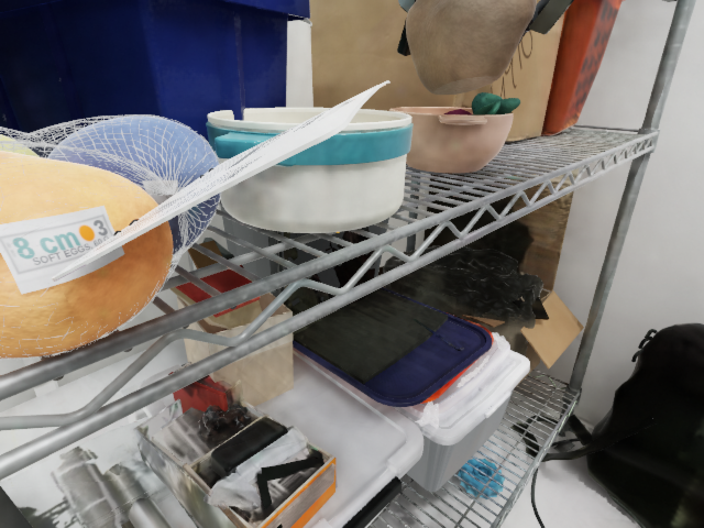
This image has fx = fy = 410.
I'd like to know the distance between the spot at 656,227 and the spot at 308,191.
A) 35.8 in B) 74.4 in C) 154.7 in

A)

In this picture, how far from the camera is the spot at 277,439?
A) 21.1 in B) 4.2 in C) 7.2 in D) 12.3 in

A)

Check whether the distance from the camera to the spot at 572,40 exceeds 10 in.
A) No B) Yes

B)

